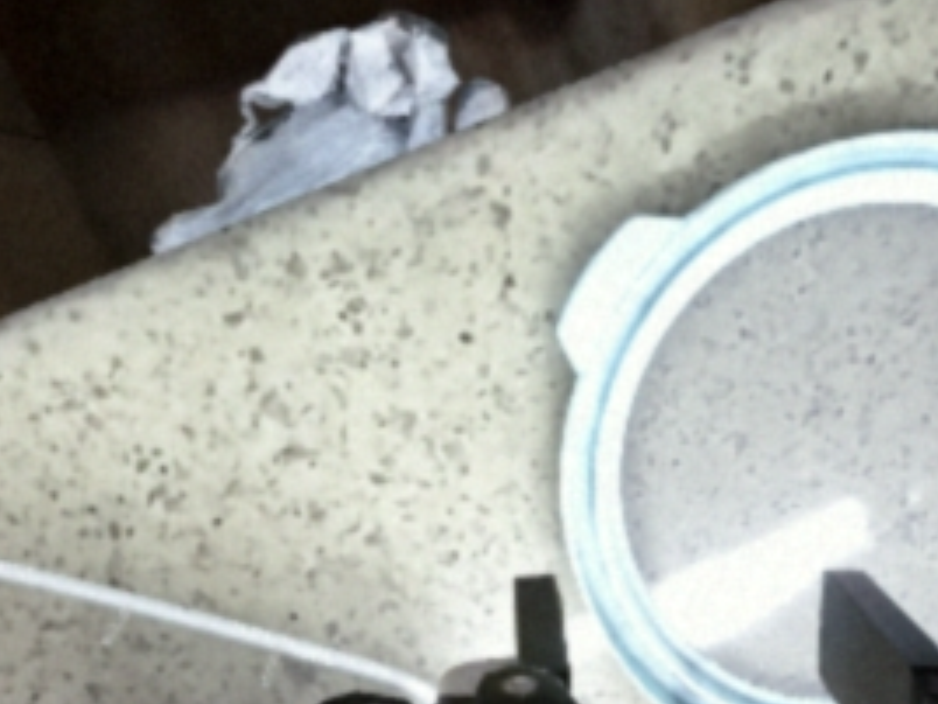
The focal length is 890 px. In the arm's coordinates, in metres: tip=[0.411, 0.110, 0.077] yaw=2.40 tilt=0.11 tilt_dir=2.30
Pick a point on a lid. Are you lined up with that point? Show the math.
Lid: at (834, 369)
Where the gripper would land: (588, 478)
Error right in the picture ≈ 0.073 m
Error up in the picture ≈ 0.028 m
Picture right, in the arm's axes = (cos(yaw), sin(yaw)) = (cos(2.40), sin(2.40)) = (-0.737, 0.675)
Picture up, in the arm's axes = (-sin(yaw), cos(yaw)) = (-0.675, -0.737)
Move = error right · picture right + error up · picture up = 0.073 · (-0.737, 0.675) + 0.028 · (-0.675, -0.737) = (-0.073, 0.029) m
Goal = tip + move = (0.411, 0.110) + (-0.073, 0.029) = (0.338, 0.139) m
Length of the move = √((-0.073)² + 0.029²) = 0.079 m
Lined up (within 0.02 m)? 0.079 ≥ 0.02, so no
